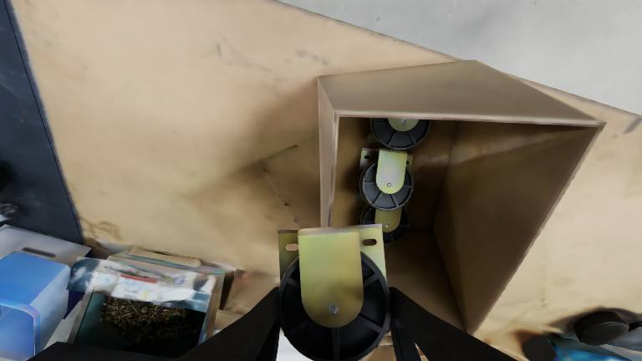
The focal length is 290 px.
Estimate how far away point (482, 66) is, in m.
0.22
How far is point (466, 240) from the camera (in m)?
0.26
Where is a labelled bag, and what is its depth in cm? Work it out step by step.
Location: (188, 297)
Opposite edges: (70, 271), (210, 296)
Span in pixels = √((210 − 70)² + (296 − 271)²) = 142 px
Physical span ≈ 14.7 cm
Depth = focal length × physical span / span in pixels = 290 × 14.7 / 142 = 30.0 cm
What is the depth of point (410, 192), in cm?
27.0
